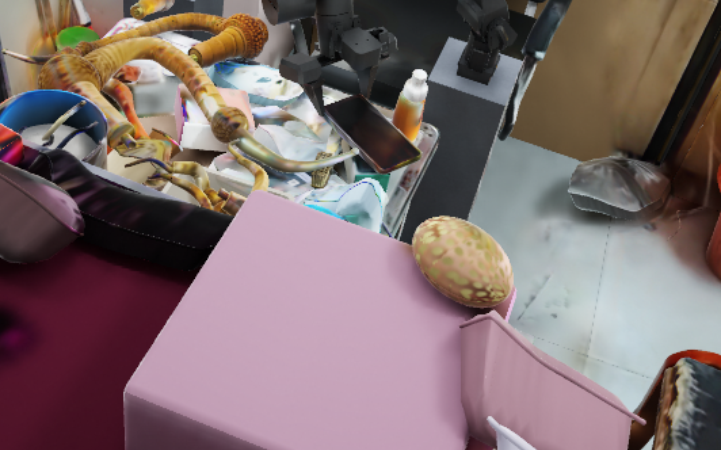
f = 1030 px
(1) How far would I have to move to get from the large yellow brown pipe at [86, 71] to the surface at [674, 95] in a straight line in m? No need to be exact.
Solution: 1.5
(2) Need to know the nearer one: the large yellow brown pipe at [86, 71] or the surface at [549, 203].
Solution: large yellow brown pipe at [86, 71]
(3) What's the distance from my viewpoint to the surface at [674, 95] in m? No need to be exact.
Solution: 2.5
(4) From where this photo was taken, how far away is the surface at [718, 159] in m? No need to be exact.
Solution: 2.6
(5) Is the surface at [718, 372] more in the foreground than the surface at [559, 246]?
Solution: yes
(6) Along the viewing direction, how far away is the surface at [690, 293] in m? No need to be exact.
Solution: 2.4
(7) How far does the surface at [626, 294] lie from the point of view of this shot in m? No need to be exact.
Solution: 2.4
